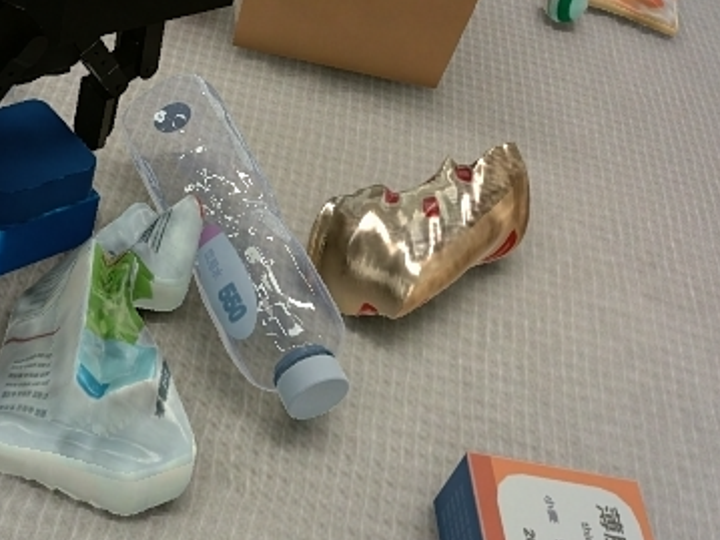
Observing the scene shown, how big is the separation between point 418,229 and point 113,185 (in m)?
0.185

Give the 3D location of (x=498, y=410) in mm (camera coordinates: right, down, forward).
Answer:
(78, 79, 644)

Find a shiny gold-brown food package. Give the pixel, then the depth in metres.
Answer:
[376, 255], 0.637 metres

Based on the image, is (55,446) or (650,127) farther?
(650,127)

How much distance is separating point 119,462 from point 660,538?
11.64 inches

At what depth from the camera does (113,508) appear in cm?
51.3

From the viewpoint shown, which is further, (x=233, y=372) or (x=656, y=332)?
(x=656, y=332)

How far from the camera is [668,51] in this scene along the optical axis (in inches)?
39.38

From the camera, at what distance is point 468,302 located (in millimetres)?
699

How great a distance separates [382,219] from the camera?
0.645 metres

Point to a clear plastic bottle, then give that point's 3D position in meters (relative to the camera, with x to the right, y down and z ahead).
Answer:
[253, 261], at (-0.055, -0.004, 0.581)

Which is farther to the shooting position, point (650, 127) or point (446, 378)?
point (650, 127)

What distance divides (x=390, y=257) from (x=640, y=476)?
185 mm

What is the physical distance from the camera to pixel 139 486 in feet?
1.665

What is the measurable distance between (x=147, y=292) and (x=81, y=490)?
0.124 m

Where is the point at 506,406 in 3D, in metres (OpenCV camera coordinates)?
(0.082, 0.077, 0.648)

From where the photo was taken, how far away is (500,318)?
2.291 feet

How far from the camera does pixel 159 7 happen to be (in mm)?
465

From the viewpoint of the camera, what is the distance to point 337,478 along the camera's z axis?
575 mm
